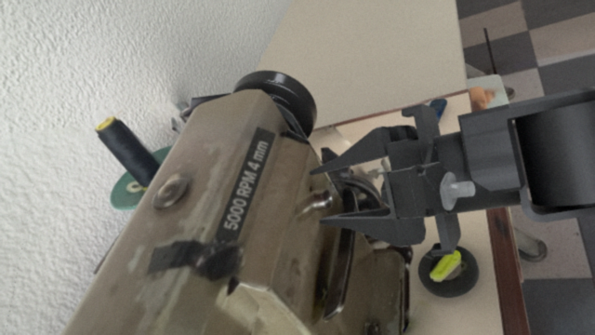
the spot at pixel (366,137) range from camera ... 28.8 cm
closer: the black thread cone at (108,128) or the small yellow green clip at (441,268) ... The small yellow green clip
sensor-to-spot at pixel (418,268) distance ... 40.2 cm
lens-to-spot at pixel (157,267) distance ... 22.4 cm
measured depth of the spot at pixel (154,320) ... 20.3 cm
viewer distance to the spot at pixel (381,264) ... 43.5 cm
